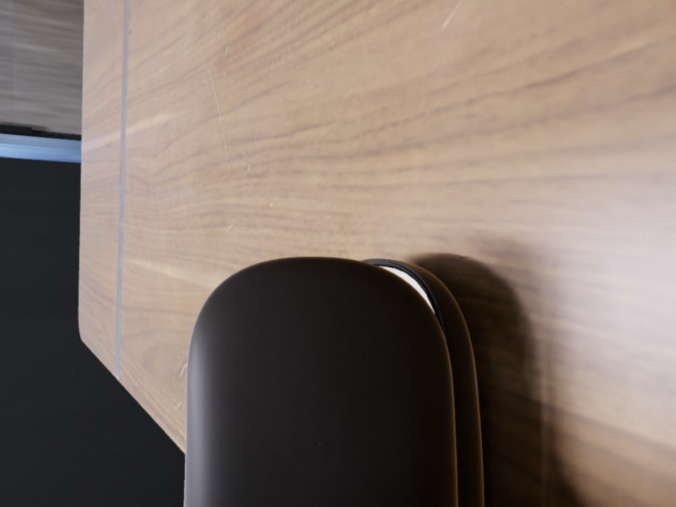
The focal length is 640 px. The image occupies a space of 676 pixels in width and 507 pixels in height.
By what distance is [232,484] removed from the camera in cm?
13.8

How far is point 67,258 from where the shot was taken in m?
1.770

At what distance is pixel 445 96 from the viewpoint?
0.622ft

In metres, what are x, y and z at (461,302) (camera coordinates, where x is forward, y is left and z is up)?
(0.183, -0.035, -0.014)

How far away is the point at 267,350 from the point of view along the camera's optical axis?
141 millimetres

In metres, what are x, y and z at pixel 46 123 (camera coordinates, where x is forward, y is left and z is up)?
(1.762, 0.803, 0.359)

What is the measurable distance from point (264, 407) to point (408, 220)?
8.8 centimetres

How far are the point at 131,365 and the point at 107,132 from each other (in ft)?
0.763

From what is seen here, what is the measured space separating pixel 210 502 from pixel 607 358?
93 mm

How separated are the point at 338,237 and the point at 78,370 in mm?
1768

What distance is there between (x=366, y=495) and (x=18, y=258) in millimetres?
1791

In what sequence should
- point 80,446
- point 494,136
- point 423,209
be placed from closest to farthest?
1. point 494,136
2. point 423,209
3. point 80,446

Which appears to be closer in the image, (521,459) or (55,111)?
(521,459)

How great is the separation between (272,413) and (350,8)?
0.523 feet

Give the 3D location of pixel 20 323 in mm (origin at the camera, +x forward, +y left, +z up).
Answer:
(1701, 844, -185)

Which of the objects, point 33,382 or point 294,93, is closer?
point 294,93

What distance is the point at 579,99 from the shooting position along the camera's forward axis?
5.86 inches

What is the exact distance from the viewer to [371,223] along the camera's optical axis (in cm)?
22.3

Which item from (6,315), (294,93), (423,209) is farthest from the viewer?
(6,315)

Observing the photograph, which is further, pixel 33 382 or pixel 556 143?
pixel 33 382

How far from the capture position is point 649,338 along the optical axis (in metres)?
0.134

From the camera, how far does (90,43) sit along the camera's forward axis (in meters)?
0.697

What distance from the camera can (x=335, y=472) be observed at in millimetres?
138
